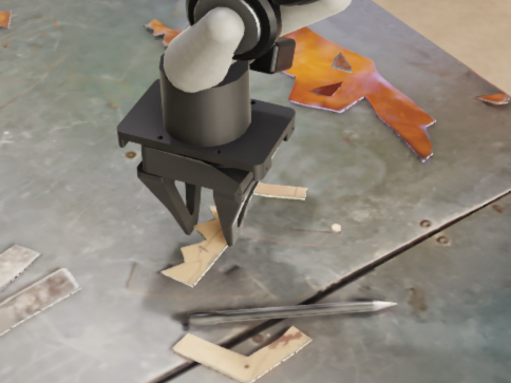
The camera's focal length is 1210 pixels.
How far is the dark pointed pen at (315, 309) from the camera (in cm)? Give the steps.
Real size ≈ 14.2 cm
Edge pixels: (187, 319), (396, 303)
Size in the image = √((396 − 187)² + (319 − 303)²) = 210 px
Distance from the camera = focal length × real size / size in the image = 1210 × 14.2 / 210 = 81.8 cm
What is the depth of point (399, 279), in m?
0.853
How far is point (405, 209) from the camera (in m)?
0.910
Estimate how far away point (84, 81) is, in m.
1.022
